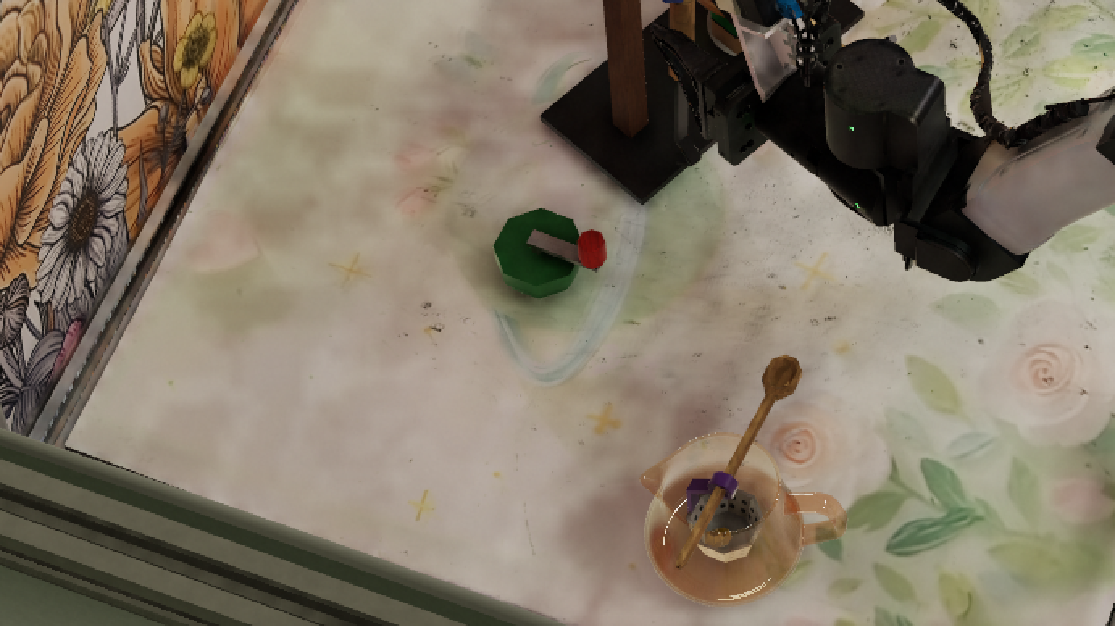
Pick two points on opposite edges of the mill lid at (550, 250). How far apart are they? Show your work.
Actual span ≈ 6.2 cm
Opposite edges: (536, 209), (564, 291)
Span in the image = √((564 − 536)² + (291 − 209)²) = 87 px
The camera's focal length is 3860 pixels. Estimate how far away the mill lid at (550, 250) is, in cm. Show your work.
Depth = focal length × actual span / span in the image = 3860 × 6.2 / 87 = 275.1 cm
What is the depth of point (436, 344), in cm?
266.0
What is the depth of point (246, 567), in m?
1.450
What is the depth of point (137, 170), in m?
2.731
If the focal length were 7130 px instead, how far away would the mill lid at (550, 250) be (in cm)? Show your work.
Depth = focal length × actual span / span in the image = 7130 × 6.2 / 87 = 508.1 cm
